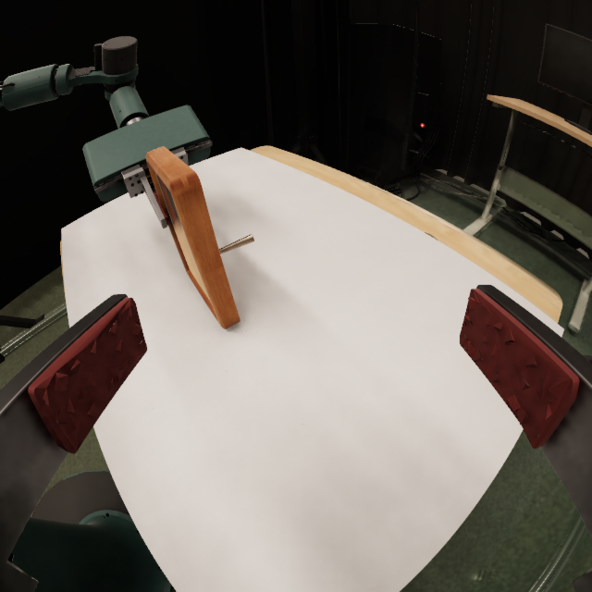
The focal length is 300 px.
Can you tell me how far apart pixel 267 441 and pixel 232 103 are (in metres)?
1.484

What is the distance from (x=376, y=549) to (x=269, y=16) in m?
1.801

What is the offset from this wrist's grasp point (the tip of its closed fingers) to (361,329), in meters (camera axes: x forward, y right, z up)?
(0.233, 0.067, -0.029)

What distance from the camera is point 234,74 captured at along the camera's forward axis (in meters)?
1.112

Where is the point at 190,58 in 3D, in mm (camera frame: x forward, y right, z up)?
(944, -463, 1038)

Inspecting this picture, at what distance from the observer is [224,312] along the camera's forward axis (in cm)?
28.6

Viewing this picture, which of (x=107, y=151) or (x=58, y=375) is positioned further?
(x=107, y=151)

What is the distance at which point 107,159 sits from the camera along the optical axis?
27.0cm

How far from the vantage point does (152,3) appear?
666mm

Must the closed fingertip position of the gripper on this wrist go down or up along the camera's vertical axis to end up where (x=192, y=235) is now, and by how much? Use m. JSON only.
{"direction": "up", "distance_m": 0.053}

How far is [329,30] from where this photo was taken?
3.373ft

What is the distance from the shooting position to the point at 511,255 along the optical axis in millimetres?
1277

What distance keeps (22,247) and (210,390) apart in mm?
1443

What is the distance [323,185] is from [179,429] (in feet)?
1.533

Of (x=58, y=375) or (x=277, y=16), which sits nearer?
(x=58, y=375)

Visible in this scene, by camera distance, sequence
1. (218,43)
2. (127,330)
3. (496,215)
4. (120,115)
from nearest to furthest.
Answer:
(127,330)
(120,115)
(218,43)
(496,215)

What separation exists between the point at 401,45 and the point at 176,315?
1.694 m

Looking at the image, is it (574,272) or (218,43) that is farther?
(574,272)

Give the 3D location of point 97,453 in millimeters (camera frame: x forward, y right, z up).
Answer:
(717, -647, -514)

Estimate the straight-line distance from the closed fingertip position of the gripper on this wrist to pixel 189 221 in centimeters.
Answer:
16.7

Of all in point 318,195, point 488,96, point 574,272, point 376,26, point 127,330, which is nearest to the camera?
point 127,330

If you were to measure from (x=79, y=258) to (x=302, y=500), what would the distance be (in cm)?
50.7

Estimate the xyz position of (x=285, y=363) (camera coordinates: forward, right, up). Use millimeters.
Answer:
(282, -10, -65)

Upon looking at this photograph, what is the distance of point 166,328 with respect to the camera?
316 mm

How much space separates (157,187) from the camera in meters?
0.272

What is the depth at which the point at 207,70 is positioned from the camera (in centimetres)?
102.2

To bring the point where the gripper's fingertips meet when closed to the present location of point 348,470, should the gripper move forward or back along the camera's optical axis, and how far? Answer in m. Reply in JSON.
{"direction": "forward", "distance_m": 0.137}
